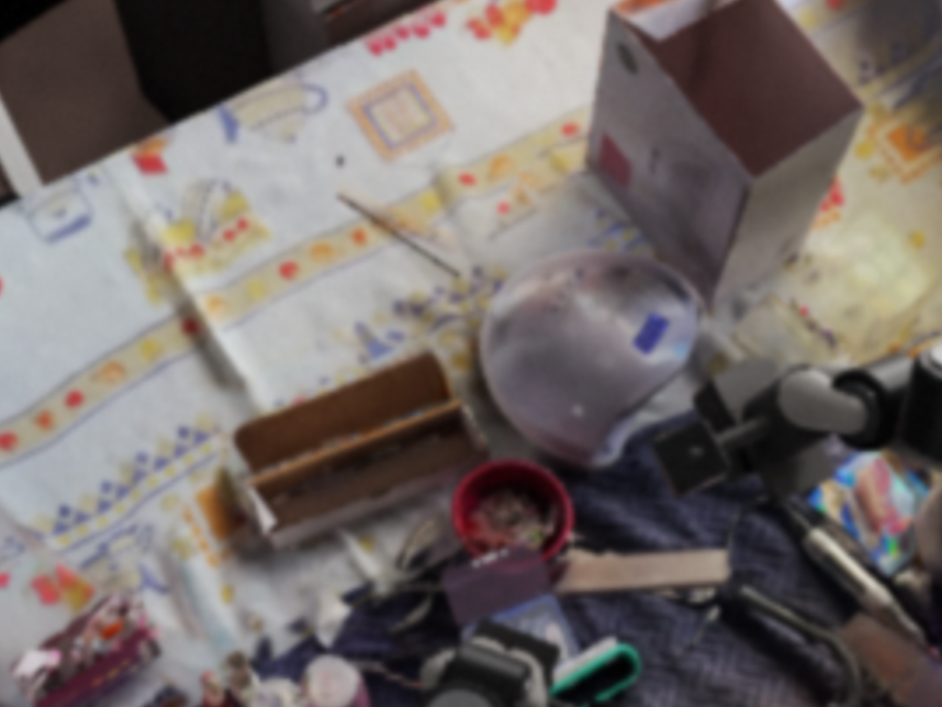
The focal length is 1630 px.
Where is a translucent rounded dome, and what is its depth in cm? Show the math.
Position in the image: (572, 365)
Edges: (519, 429), (644, 255)
Span in pixels = √((644 - 519)² + (429 - 255)²) = 214 px
True span ≈ 18.3 cm
Depth = focal length × true span / span in pixels = 1630 × 18.3 / 214 = 139.4 cm
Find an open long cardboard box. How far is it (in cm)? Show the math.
Position in the image: (456, 442)
Edges: (248, 493), (465, 408)
Span in pixels = √((465 - 248)² + (493 - 408)²) = 233 px
True span ≈ 19.8 cm
Depth = focal length × true span / span in pixels = 1630 × 19.8 / 233 = 138.5 cm
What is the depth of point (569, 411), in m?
1.360
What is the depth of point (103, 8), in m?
2.537
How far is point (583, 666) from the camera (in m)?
1.316
